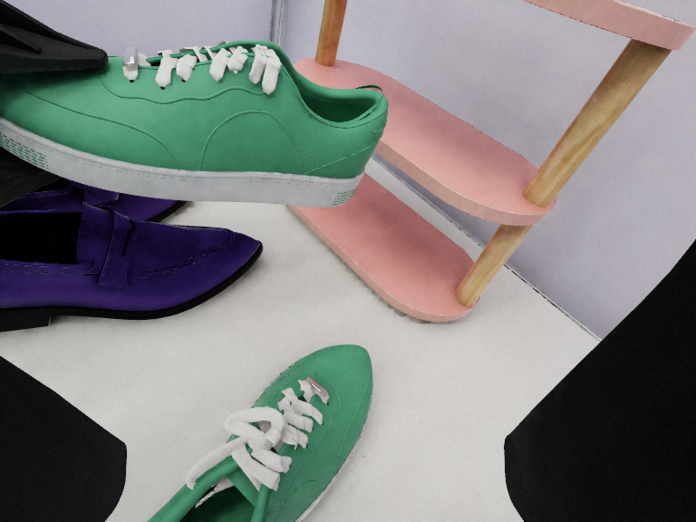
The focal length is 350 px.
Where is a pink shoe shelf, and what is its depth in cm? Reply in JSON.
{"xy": [424, 276], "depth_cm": 50.2}
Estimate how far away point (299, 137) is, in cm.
27.4
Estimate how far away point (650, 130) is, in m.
0.445
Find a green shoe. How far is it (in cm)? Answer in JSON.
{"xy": [244, 150], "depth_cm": 26.3}
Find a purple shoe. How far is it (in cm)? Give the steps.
Position in the image: (110, 242)
Edges: (125, 215), (134, 319)
Span in the image = sqrt((134 - 125)^2 + (319 - 215)^2) = 104 px
Real span: about 10.9 cm
Depth = focal length * real span / span in the image = 350 * 10.9 / 104 = 36.7 cm
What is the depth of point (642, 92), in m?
0.439
